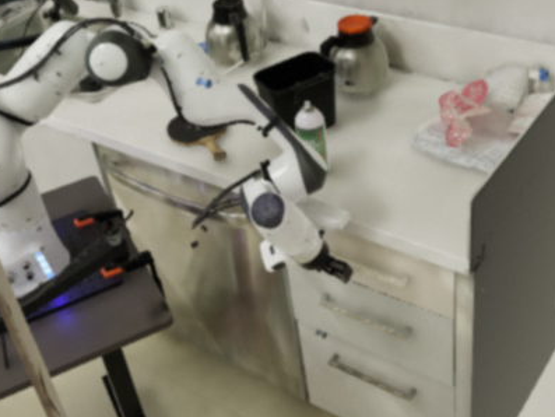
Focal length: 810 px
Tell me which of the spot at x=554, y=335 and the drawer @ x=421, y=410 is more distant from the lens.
The spot at x=554, y=335
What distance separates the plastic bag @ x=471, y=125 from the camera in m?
1.81 metres
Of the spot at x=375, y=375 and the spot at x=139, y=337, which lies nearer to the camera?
The spot at x=139, y=337
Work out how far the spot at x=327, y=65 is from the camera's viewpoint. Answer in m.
1.99 metres
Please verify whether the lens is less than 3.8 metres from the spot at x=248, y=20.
Yes
